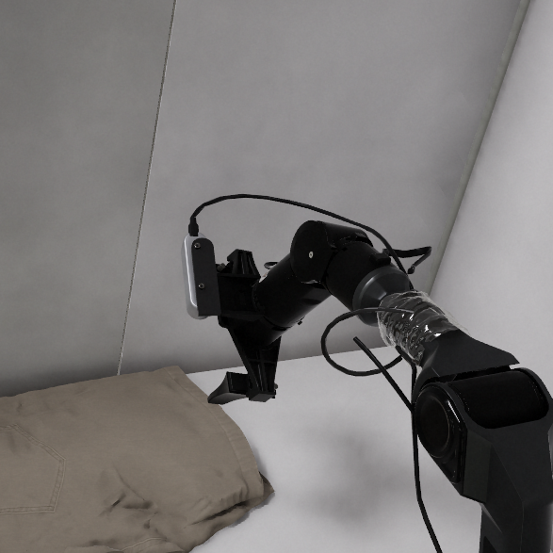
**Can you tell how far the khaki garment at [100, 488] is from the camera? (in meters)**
1.37

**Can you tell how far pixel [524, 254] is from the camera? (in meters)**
1.53

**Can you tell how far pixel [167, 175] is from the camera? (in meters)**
1.40

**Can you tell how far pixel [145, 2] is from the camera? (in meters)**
1.25

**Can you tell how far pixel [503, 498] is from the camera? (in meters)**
0.96

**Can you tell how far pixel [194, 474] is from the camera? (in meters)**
1.41

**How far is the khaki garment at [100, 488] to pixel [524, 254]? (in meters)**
0.57

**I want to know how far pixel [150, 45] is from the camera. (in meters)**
1.29

